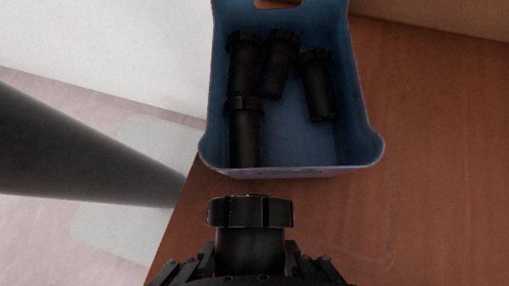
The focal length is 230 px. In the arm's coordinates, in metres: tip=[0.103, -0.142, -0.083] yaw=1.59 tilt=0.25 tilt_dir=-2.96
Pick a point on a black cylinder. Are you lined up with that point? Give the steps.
Black cylinder: at (273, 58)
Going straight down, the gripper lands at: (251, 252)
Gap right in the image ≈ 0.023 m
Gap up in the image ≈ 0.226 m
Image right, in the arm's axes = (cos(yaw), sin(yaw)) = (cos(1.59), sin(1.59)) = (-0.019, 1.000)
Image up, in the arm's axes = (-sin(yaw), cos(yaw)) = (-1.000, -0.019)
Move = gap right × image right + gap up × image up = 0.023 × (-0.019, 1.000) + 0.226 × (-1.000, -0.019) = (-0.226, 0.019) m
Target = tip + move = (0.103, -0.142) + (-0.226, 0.019) = (-0.123, -0.123) m
Distance to move = √((-0.226)² + 0.019²) = 0.227 m
Lined up (within 0.02 m)? 0.227 ≥ 0.02, so no
